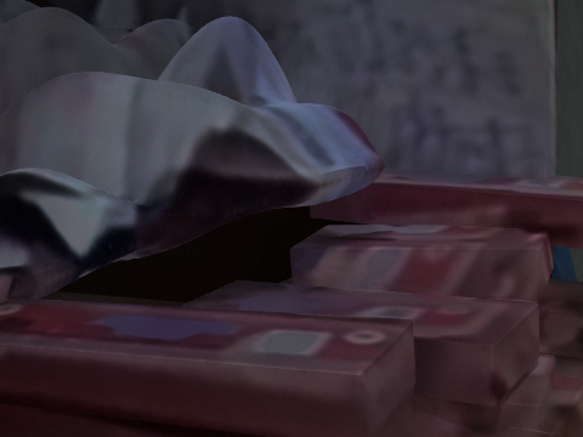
What's the z-distance of the spot at pixel (565, 356) from the camera? Reply in plain English.
The spot at pixel (565, 356) sits about 17.7 cm away.

ok so the spot at pixel (494, 321) and the spot at pixel (476, 68), which one is further away from the camera in this shot
Reply in plain English.
That would be the spot at pixel (476, 68).

Please tell me the depth of the spot at pixel (277, 182) as seen from the camera. Reply in plain English.
17.2 cm, roughly.

distance camera the spot at pixel (61, 49)
Reply in plain English.
About 18.3 cm from the camera.

